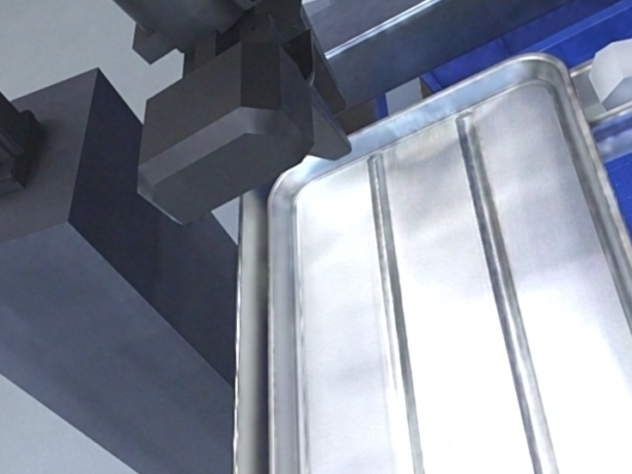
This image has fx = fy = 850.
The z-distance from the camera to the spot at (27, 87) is 219.8 cm.
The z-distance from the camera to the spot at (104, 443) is 69.7 cm.
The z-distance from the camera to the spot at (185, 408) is 65.7 cm.
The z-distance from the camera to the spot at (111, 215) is 53.5 cm.
